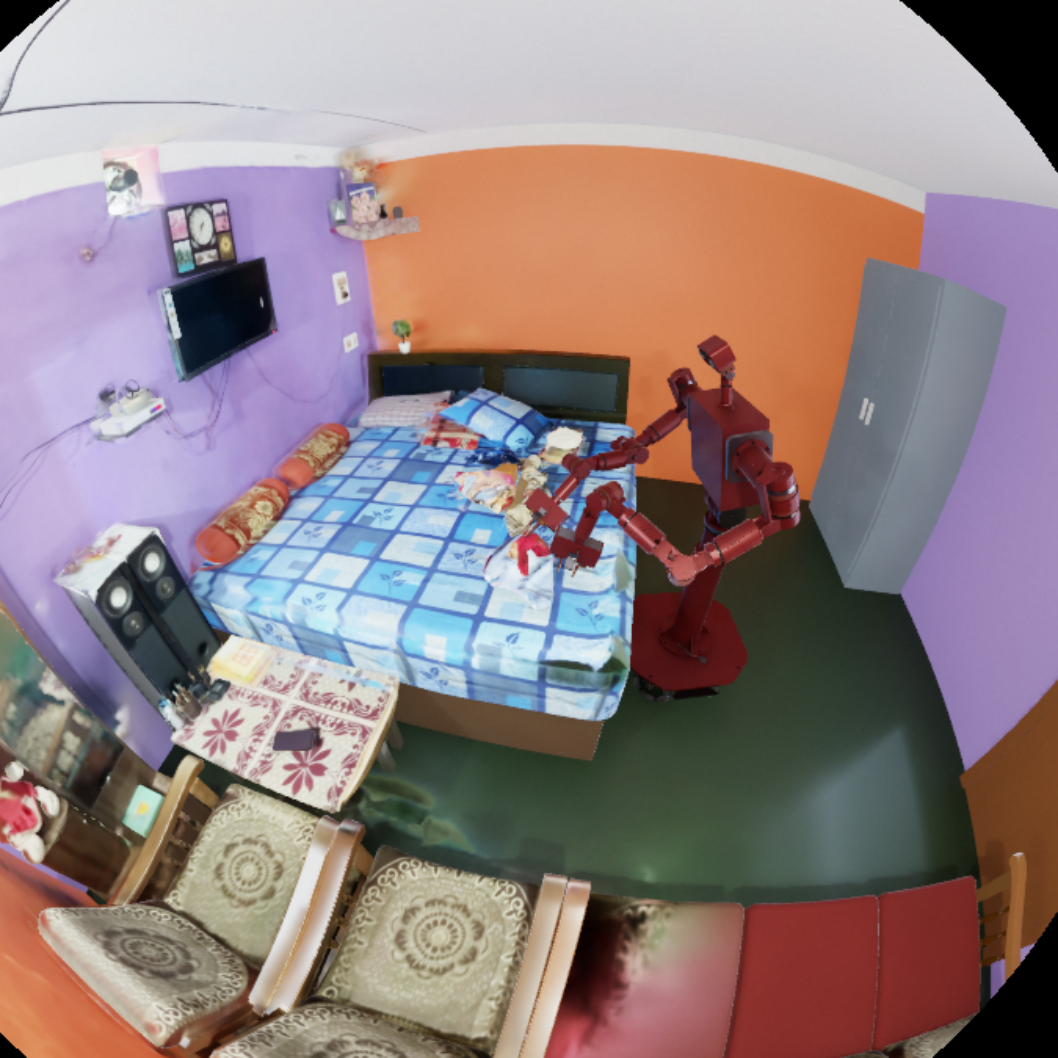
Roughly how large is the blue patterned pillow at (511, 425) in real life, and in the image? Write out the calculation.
Real size ≈ 51.5 cm
Endpoints: (460, 400), (539, 439)
Apparent size = √((539 − 460)² + (439 − 400)²) = 88 px
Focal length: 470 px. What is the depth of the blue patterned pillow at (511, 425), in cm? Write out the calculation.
Depth = focal length × real size ÷ apparent size = 470 × 51.5 ÷ 88 = 275.1 cm
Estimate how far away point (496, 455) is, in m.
2.249
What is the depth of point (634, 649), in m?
1.925
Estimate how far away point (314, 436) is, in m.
2.628
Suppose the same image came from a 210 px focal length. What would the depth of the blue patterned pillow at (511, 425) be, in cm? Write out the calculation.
Depth = focal length × real size ÷ apparent size = 210 × 51.5 ÷ 88 = 122.9 cm
